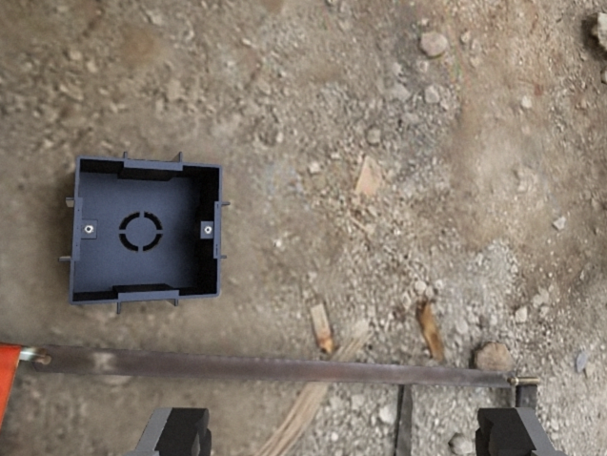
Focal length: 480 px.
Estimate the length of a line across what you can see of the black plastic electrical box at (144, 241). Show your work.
Physical size ≈ 6.4 cm
Edges: (144, 159), (144, 301)
Size in the image = 301 − 159 = 142 px
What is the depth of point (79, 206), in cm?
20.9
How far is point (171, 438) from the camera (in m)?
0.126
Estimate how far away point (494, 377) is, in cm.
34.5
